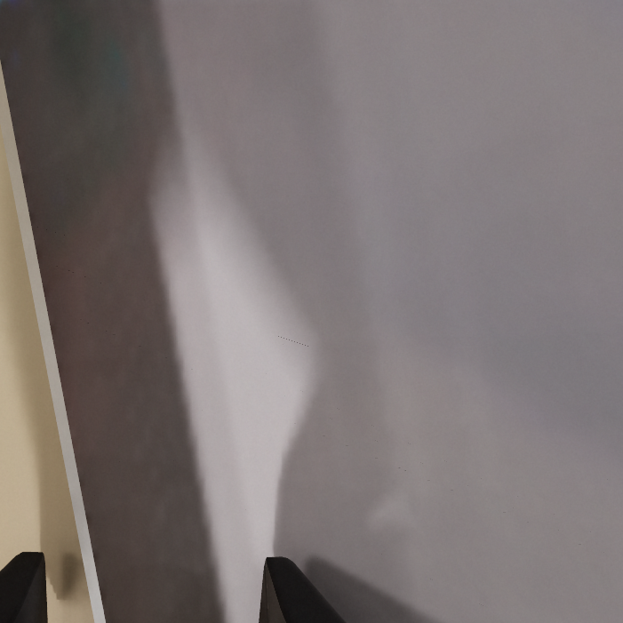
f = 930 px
I want to point straight at the spot at pixel (x=229, y=163). In my camera view, up or down? Tell me briefly.
Up in the wrist-cam view.
Alignment to the spot at pixel (x=205, y=291), two components please: lateral and vertical. Roughly is fine. Tell me briefly.
Correction is 1 cm to the right and 3 cm up.
lateral offset of the spot at pixel (x=229, y=163) from the gripper fingers? Roughly is fine. Tell me briefly.
Best guess: 1 cm to the right.
